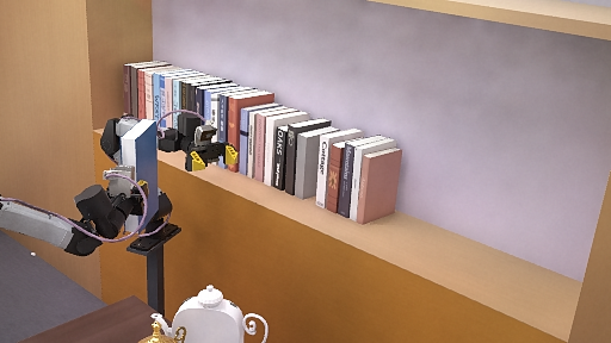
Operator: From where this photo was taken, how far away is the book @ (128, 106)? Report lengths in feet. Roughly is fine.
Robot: 9
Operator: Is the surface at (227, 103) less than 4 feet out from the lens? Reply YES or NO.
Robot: NO.
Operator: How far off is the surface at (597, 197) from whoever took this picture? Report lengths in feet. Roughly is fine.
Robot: 6
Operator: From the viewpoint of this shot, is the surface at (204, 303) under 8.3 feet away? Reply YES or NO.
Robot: YES.
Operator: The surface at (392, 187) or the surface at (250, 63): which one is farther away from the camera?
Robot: surface at (250, 63)
